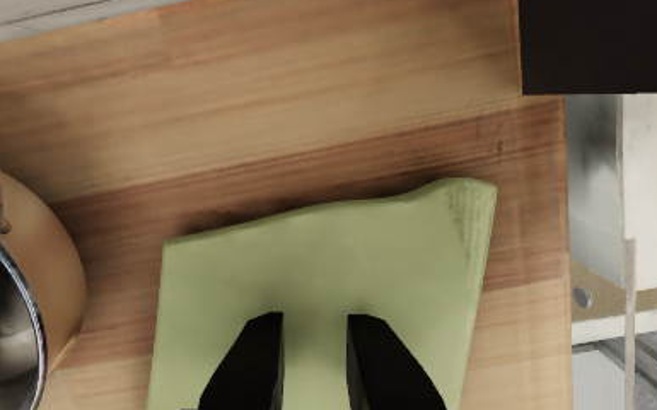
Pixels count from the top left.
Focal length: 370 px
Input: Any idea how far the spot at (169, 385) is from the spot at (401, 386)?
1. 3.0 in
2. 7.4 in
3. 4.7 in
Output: 1
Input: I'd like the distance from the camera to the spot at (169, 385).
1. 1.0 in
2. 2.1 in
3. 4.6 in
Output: 3
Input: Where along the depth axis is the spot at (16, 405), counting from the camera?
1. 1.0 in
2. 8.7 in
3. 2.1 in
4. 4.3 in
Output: 4
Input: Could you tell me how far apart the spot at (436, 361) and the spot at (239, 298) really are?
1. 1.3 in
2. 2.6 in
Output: 2
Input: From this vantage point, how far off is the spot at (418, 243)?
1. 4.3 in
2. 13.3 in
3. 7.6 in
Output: 1
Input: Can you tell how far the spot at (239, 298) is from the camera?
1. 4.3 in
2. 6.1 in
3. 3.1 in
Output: 1
